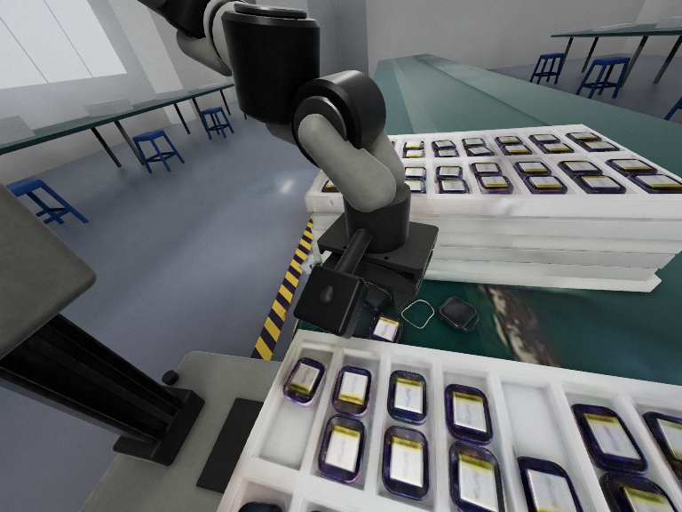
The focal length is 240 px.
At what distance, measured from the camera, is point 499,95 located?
131.2cm

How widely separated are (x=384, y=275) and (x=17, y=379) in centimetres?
58.6

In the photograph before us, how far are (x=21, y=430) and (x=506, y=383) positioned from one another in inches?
64.52

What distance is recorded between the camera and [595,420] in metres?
0.210

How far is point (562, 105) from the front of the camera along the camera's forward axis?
102.9cm

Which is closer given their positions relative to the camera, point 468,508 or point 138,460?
point 468,508

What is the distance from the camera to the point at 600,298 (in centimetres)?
32.5

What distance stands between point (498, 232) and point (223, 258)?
1.626 metres

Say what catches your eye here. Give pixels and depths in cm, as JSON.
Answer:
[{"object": "open casing", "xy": [598, 428], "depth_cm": 20.6}, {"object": "white tray", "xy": [538, 204], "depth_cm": 28.3}]

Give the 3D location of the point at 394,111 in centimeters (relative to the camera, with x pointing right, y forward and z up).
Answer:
(29.3, 132.6, 78.6)

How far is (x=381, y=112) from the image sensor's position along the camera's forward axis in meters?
0.177

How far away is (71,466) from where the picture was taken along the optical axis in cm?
82.3

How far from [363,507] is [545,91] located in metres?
1.826

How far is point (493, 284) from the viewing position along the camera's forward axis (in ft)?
1.192

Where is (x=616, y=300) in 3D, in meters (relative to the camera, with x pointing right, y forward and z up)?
(0.362, 0.320, -0.059)

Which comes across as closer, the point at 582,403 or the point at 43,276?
the point at 582,403

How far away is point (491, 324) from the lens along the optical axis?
31.5cm

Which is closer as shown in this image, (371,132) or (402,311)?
(371,132)
